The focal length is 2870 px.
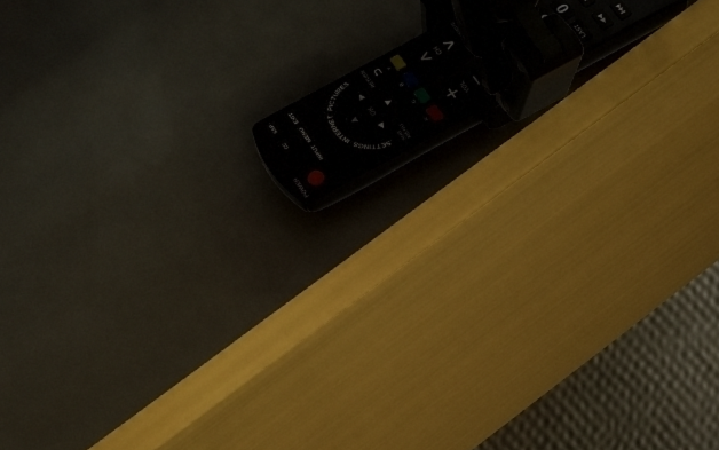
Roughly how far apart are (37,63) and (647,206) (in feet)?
1.042

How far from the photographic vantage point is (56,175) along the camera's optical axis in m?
1.334

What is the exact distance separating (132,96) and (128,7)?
0.052m

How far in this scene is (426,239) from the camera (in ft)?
3.645

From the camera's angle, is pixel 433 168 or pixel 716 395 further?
pixel 716 395

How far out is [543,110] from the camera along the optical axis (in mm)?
1337

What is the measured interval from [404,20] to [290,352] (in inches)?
12.44

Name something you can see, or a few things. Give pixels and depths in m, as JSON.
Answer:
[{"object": "black remote", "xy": [428, 104], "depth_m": 1.297}]

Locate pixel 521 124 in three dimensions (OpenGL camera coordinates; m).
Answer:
(0.075, 0.047, -1.334)

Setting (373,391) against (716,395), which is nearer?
(373,391)

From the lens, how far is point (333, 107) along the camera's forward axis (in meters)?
1.298

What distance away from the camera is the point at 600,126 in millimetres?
1139

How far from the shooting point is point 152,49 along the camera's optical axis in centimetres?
136.7

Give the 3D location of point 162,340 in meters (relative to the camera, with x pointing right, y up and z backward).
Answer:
(-0.089, -0.052, -1.287)

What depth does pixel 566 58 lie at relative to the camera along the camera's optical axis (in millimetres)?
1206

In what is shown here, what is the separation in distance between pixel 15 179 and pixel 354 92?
0.545 ft

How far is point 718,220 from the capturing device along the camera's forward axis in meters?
1.294

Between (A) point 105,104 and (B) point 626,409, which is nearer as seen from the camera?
(A) point 105,104
